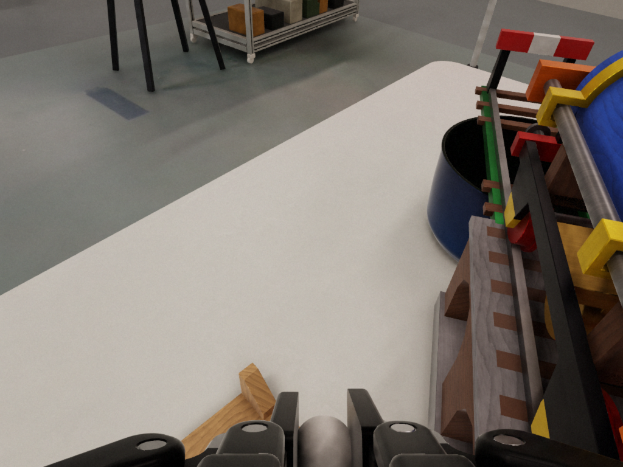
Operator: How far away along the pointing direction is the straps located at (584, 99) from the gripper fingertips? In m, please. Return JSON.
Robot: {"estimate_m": 0.055}
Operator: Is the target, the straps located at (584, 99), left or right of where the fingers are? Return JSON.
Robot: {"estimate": "right"}
